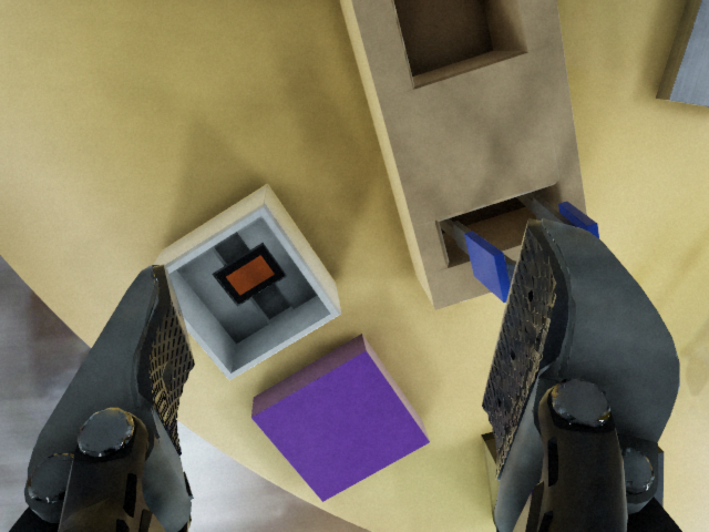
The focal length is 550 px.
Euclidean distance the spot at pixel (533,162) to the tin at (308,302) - 4.5 inches.
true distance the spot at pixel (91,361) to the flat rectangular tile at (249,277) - 5.9 inches.
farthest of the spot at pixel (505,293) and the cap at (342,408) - The cap at (342,408).
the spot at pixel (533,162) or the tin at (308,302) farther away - The tin at (308,302).
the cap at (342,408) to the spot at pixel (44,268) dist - 6.0 inches.
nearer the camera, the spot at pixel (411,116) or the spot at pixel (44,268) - The spot at pixel (411,116).
